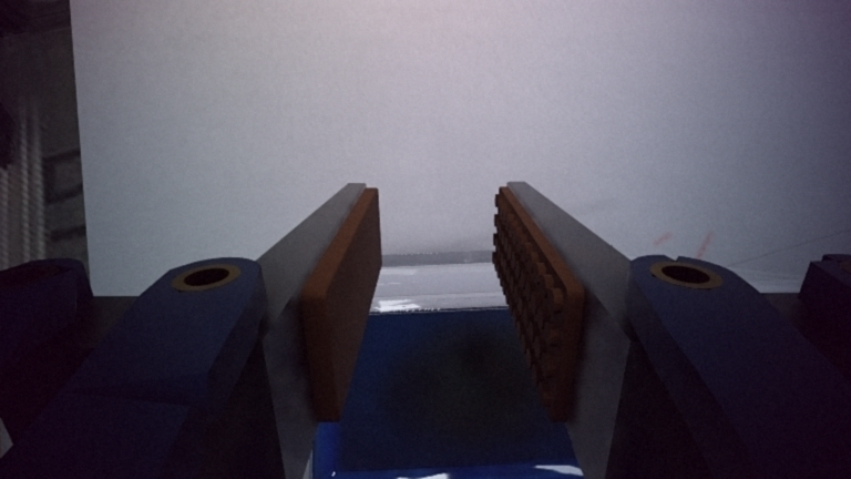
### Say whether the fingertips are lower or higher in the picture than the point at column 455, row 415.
In the picture, the fingertips appear higher than the point at column 455, row 415.

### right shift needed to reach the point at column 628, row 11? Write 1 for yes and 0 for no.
1

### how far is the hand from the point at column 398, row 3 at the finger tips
Something like 19.0 cm.

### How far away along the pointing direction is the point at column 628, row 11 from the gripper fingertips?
Looks like 17.0 cm.

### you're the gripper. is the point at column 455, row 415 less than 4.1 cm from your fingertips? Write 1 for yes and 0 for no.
0

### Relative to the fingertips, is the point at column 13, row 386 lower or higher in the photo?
The point at column 13, row 386 is lower in the photo.

